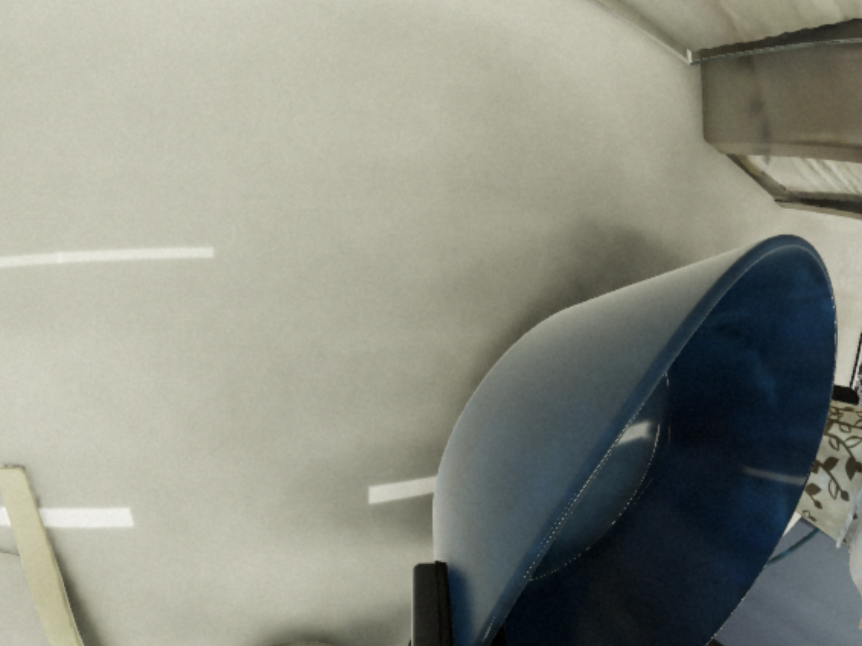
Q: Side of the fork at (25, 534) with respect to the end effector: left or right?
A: left
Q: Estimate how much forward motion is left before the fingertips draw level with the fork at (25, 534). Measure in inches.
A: 0.2
